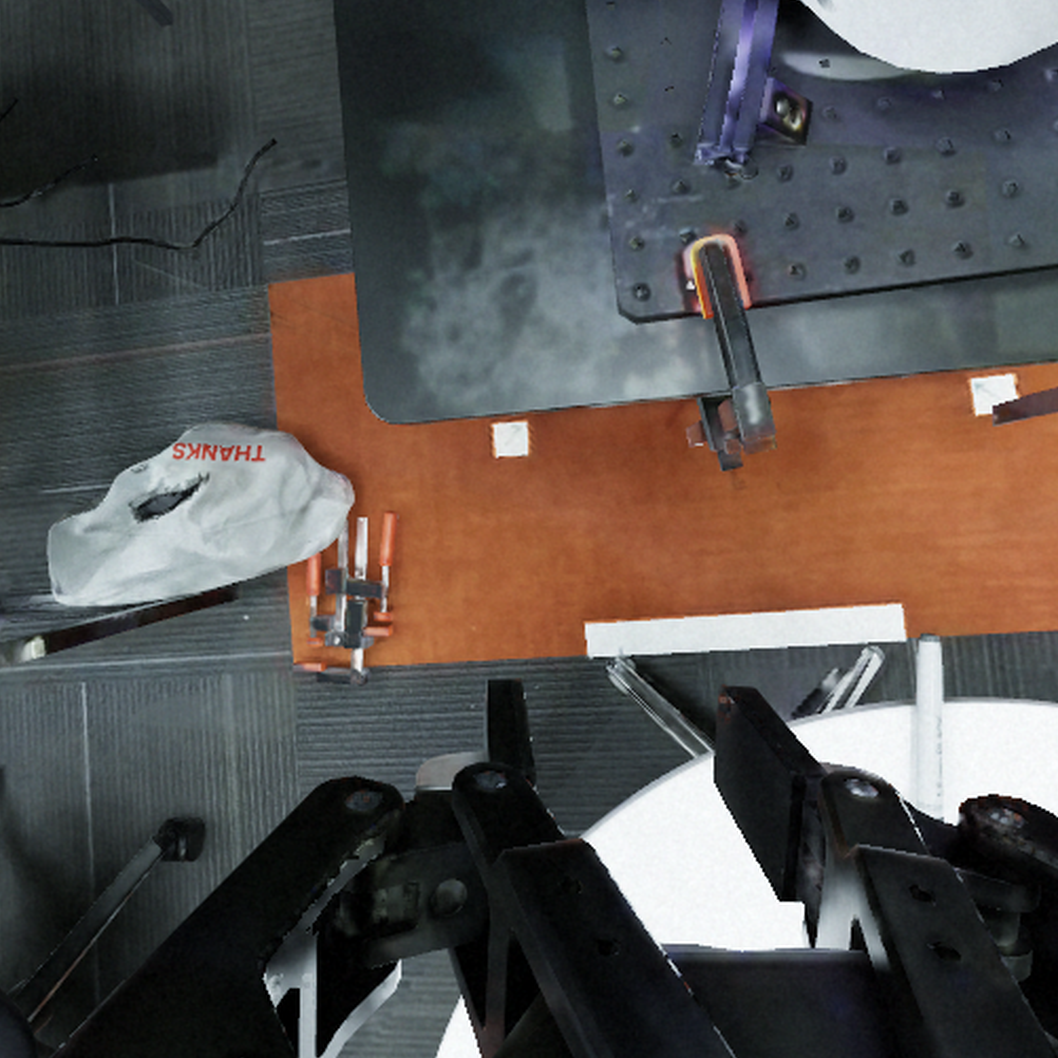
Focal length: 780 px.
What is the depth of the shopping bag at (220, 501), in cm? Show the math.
Real size ≈ 37.3 cm
Opposite edges: (48, 549), (329, 471)
Size in pixels = √((329 − 48)² + (549 − 471)²) = 292 px
Depth = focal length × real size / size in pixels = 780 × 37.3 / 292 = 99.6 cm
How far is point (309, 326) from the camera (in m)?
1.234
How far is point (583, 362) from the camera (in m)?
0.417
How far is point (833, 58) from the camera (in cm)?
39.0
